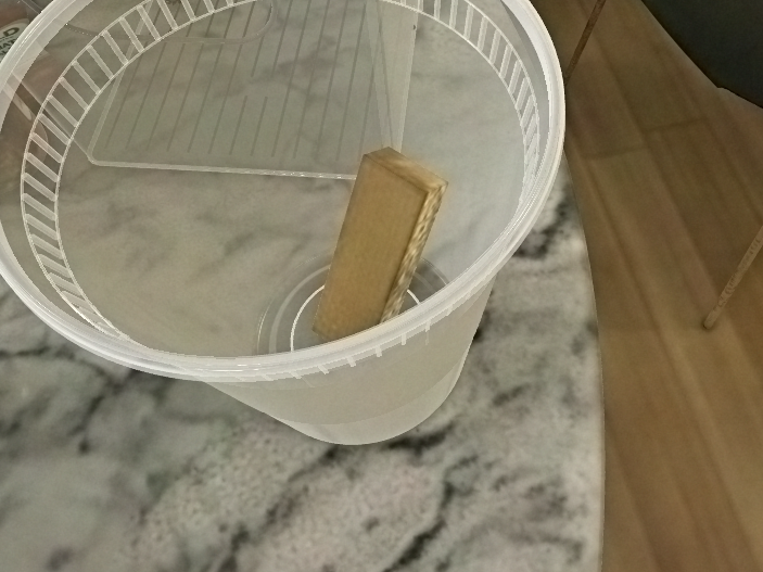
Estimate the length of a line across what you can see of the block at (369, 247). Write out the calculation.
Actual size ≈ 2.9 cm
Endpoints: (338, 236), (416, 266)
Size in the image = √((416 - 338)² + (266 - 236)²) = 84 px
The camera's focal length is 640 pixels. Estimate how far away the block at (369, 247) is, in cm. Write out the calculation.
Distance from the camera = focal length · actual size / size in the image = 640 · 2.9 / 84 = 22.1 cm
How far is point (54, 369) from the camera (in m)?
0.249
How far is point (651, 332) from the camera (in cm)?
103.9
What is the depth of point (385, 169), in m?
0.199
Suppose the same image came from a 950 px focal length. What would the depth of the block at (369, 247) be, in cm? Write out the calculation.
Distance from the camera = focal length · actual size / size in the image = 950 · 2.9 / 84 = 32.8 cm
